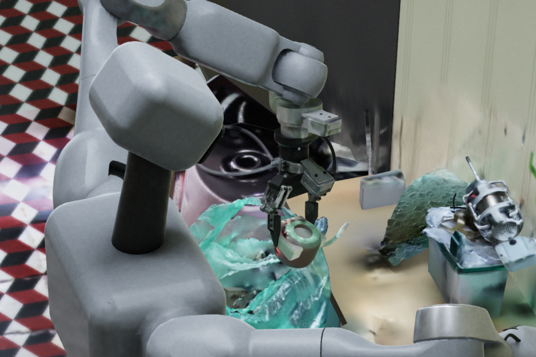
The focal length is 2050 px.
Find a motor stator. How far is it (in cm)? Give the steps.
Location: (296, 249)
Edge pixels: (292, 217), (320, 247)
Size in the image = √((320 − 292)² + (247 − 217)²) = 41 px
True size ≈ 7.3 cm
Depth = focal length × true size ÷ size in the image = 2050 × 7.3 ÷ 41 = 365.0 cm
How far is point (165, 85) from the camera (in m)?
2.67
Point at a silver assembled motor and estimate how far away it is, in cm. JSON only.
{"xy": [482, 194], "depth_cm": 365.8}
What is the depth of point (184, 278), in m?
2.81
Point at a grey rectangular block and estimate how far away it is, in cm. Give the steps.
Location: (386, 188)
Edge pixels: (359, 195), (405, 184)
Size in the image = √((405 − 359)² + (195 − 184)²) = 47 px
True size ≈ 9.2 cm
Depth = focal length × true size ÷ size in the image = 2050 × 9.2 ÷ 47 = 401.3 cm
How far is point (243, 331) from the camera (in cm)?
271.5
